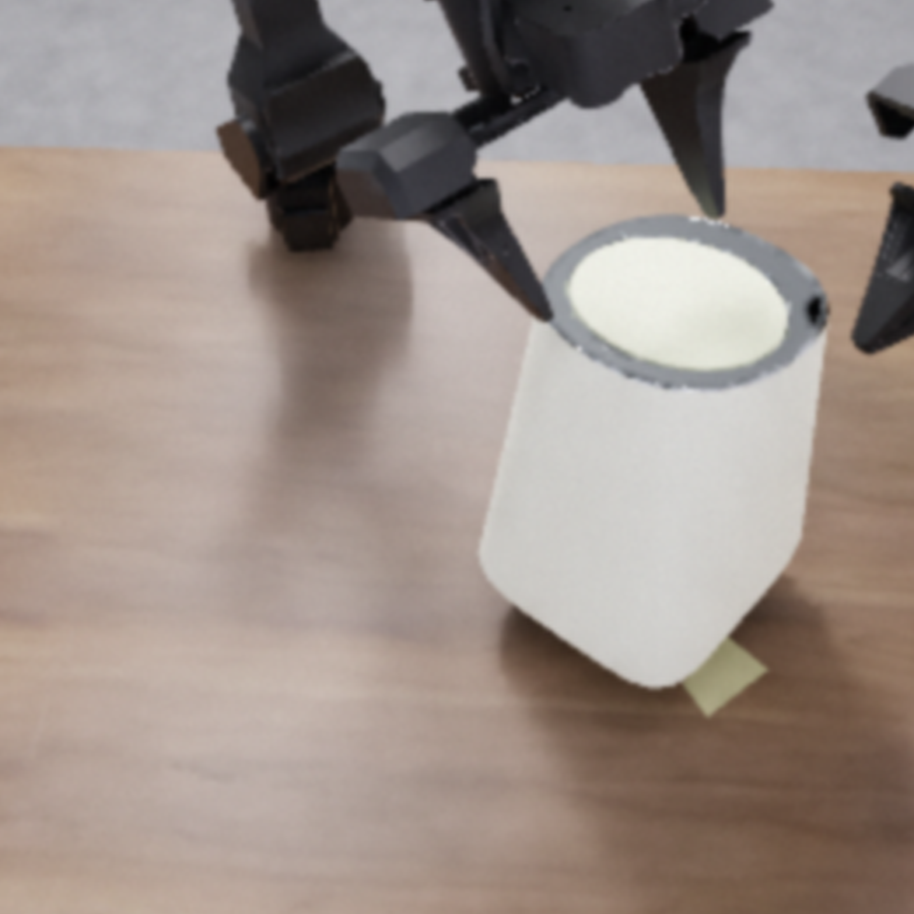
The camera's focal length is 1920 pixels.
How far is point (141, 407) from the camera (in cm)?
111.2
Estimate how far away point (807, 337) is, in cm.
84.9
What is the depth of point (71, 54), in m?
2.430
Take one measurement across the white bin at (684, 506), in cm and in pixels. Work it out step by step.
Real size ≈ 14.8 cm
Opposite edges: (511, 420), (804, 489)
Size in the image = √((804 - 511)² + (489 - 420)²) = 301 px
